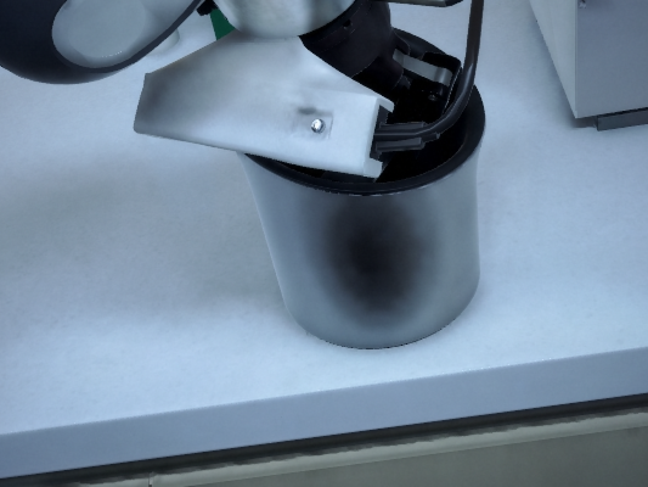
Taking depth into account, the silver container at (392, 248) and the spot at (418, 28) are eighteen inches apart.
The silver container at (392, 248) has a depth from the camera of twenty-five inches.
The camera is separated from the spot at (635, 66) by thirty-two inches.
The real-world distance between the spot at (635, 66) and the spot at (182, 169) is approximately fifteen inches.
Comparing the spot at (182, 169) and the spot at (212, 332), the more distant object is the spot at (182, 169).
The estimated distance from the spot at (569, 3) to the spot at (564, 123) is four inches.
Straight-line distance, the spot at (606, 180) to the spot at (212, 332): thirteen inches.
